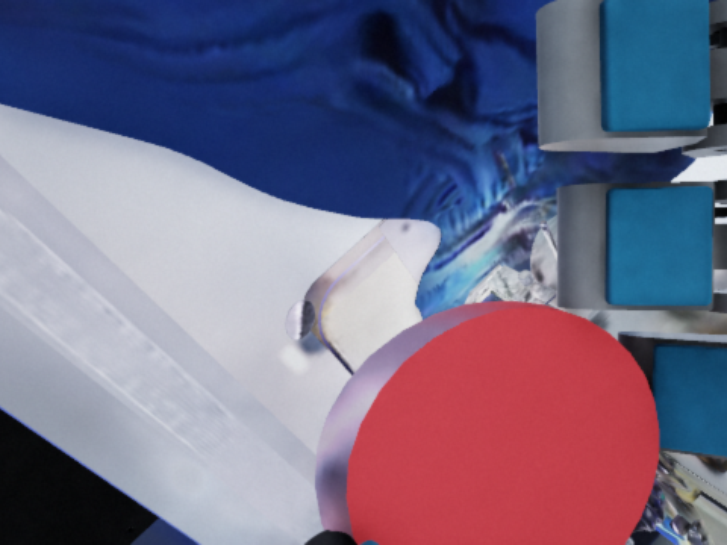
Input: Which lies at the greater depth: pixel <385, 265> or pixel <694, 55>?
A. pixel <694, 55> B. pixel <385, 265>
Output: B
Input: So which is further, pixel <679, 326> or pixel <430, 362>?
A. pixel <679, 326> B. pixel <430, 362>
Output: A
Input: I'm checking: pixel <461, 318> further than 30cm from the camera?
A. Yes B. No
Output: B
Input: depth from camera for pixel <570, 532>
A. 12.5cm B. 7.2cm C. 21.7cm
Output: A
